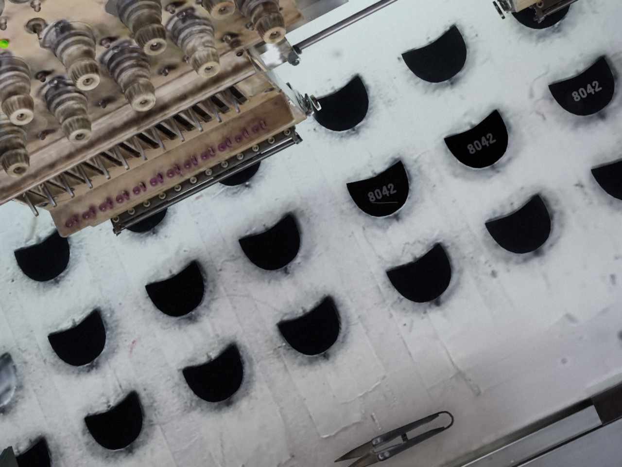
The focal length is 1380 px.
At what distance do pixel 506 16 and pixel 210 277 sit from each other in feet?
1.145

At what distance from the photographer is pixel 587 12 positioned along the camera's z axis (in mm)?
1197

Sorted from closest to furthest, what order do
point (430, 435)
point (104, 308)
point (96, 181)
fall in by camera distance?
point (96, 181) < point (430, 435) < point (104, 308)

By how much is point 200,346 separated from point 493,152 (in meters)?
0.310

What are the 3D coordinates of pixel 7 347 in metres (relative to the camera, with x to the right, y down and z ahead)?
(-0.278, 0.104, 1.259)

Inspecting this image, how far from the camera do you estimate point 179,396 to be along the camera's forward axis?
122.3cm

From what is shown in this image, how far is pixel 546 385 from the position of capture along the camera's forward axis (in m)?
1.163

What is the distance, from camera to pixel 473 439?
1.169 m

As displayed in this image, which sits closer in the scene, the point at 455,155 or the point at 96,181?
the point at 96,181

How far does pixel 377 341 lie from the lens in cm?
119.5

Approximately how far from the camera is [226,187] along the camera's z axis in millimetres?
1239

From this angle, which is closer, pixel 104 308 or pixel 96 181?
pixel 96 181

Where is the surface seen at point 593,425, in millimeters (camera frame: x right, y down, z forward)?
(235, 159, 1143)

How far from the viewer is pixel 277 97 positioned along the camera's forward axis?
104.9 centimetres

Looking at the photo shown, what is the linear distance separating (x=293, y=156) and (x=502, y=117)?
0.619 ft

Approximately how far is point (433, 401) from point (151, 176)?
318 millimetres

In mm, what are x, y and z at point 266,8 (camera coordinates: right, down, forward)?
(-28, -144, 877)

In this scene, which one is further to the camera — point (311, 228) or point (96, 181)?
point (311, 228)

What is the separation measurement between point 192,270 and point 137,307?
61 mm

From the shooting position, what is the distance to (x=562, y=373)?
1.162 m

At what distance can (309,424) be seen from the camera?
1197mm

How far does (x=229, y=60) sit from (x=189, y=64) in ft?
0.094

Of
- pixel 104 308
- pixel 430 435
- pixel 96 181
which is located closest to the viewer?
pixel 96 181
